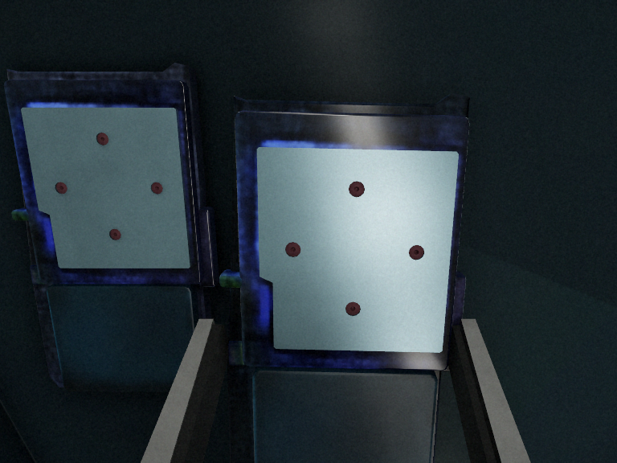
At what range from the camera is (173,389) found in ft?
0.324

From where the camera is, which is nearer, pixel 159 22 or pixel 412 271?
pixel 412 271

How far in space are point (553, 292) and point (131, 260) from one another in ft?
0.530

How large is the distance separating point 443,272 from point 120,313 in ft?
0.384

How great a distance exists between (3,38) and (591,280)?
0.769 ft

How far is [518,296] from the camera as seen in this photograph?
151 mm

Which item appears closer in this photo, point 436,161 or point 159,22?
point 436,161

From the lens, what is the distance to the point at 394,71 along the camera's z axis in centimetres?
13.6

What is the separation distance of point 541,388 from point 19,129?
0.725 ft

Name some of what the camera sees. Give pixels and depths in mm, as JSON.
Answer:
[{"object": "housing", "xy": [90, 227], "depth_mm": 144}]

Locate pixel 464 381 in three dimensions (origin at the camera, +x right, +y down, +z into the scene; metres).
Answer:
(0.040, 0.038, 0.096)

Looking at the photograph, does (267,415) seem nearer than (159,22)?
Yes

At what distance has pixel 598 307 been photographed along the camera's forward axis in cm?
14.9

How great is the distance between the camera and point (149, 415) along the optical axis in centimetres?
17.6

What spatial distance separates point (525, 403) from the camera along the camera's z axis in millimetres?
161

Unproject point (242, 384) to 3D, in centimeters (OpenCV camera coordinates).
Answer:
(-1.9, 4.6, 11.9)

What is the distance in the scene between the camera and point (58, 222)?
144 millimetres

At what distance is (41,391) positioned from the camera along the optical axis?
17.8 centimetres
